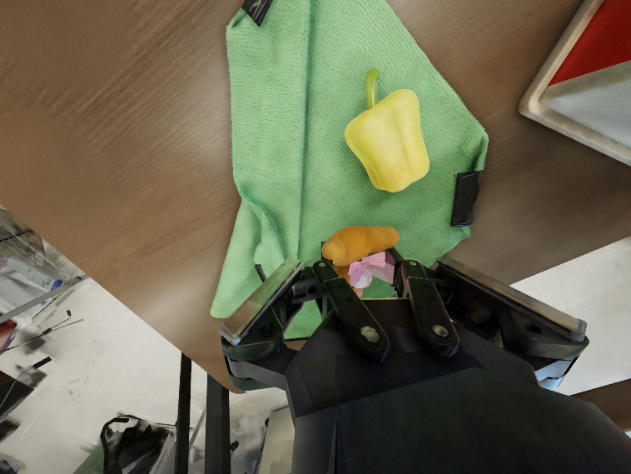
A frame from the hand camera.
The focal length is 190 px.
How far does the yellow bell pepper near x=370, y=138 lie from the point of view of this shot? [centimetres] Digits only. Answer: 11.7
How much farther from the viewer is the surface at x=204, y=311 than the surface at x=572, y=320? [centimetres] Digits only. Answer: 15.9
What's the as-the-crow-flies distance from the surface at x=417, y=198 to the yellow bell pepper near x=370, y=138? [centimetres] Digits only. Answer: 8.6
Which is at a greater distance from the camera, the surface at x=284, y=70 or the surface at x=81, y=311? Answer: surface at x=81, y=311
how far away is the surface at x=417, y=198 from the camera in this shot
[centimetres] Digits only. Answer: 17.5
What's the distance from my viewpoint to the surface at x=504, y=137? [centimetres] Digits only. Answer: 15.7
